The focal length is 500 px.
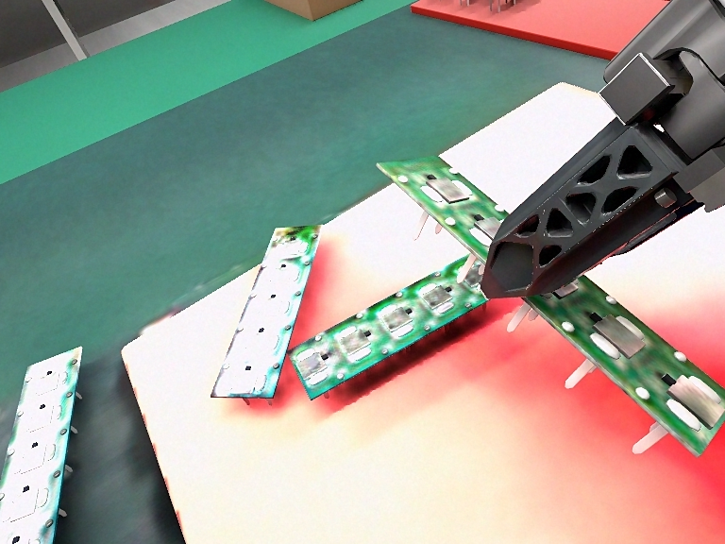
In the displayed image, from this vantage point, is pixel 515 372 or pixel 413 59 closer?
pixel 515 372

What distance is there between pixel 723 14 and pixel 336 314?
28.0cm

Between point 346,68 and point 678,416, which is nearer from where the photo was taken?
point 678,416

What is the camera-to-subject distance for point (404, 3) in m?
0.834

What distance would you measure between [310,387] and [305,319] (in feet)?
0.267

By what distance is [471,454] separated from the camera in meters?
0.267

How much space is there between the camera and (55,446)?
0.312 m

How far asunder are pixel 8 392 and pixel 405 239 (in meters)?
0.336

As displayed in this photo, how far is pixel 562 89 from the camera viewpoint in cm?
51.1

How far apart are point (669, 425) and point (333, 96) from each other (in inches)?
22.65

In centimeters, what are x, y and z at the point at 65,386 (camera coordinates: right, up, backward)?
(-20.7, -8.0, -34.6)

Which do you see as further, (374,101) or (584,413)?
(374,101)

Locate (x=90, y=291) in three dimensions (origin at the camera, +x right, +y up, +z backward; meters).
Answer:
(-0.252, -0.018, -0.460)

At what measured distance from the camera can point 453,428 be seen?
0.280 m

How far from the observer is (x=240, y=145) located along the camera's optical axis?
0.600 metres

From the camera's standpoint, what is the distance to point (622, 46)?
546mm

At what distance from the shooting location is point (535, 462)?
25.7 cm
